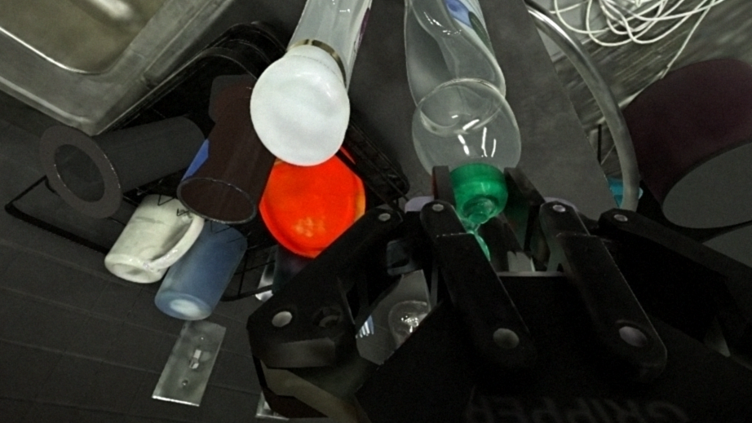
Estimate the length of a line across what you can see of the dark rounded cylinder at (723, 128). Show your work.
Physical size ≈ 63.4 cm
Opposite edges: (704, 61), (750, 220)
Apparent size = sqrt((750 - 704)^2 + (220 - 61)^2) = 166 px
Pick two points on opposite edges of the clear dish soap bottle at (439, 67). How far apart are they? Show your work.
Physical size ≈ 5.3 cm
Opposite edges: (407, 70), (497, 63)
Apparent size = sqrt((497 - 407)^2 + (70 - 63)^2) = 90 px
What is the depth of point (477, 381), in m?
0.066
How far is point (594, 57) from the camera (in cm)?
130.8
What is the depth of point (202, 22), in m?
0.355
